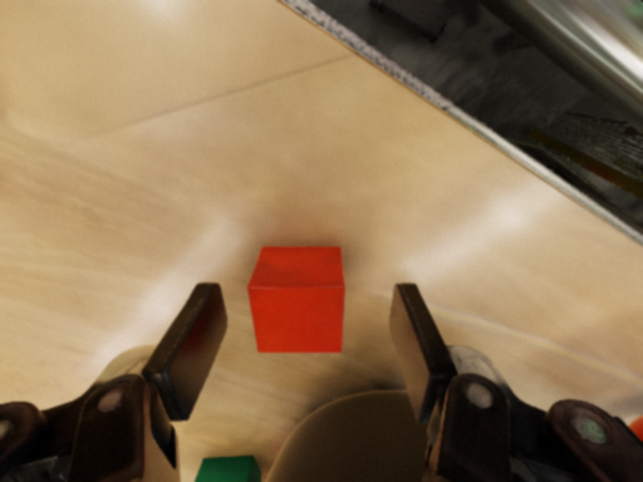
the red toy block seen at (284, 316) depth (from camera) = 100 mm.
extra depth of point (535, 92) over point (455, 226) = 753 mm.
depth at point (543, 137) = 862 mm.
point (225, 203) vs point (197, 443) closest = Point (225, 203).
point (484, 23) camera distance = 783 mm.
